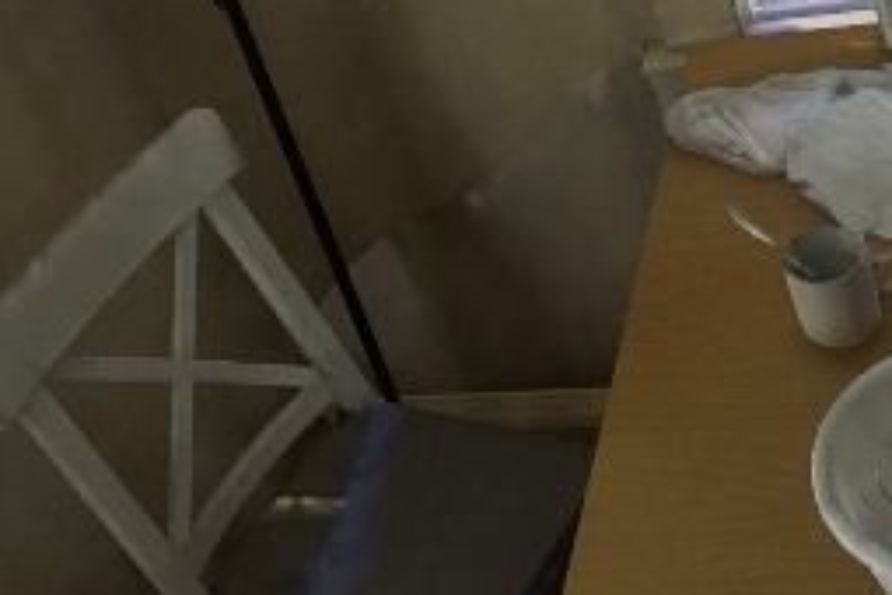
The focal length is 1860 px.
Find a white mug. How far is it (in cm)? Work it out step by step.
Position in the image: (820, 313)
Edges: (809, 335), (859, 234)
Span in the image = sqrt((859 - 809)**2 + (335 - 234)**2) = 113 px
Real span ~ 11.1 cm
Distance = focal length * real span / span in the image = 1860 * 11.1 / 113 = 182.7 cm
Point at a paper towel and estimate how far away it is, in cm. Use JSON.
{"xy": [865, 134], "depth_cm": 202.7}
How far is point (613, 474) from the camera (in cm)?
179.4
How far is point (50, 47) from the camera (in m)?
2.397
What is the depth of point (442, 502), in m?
2.223
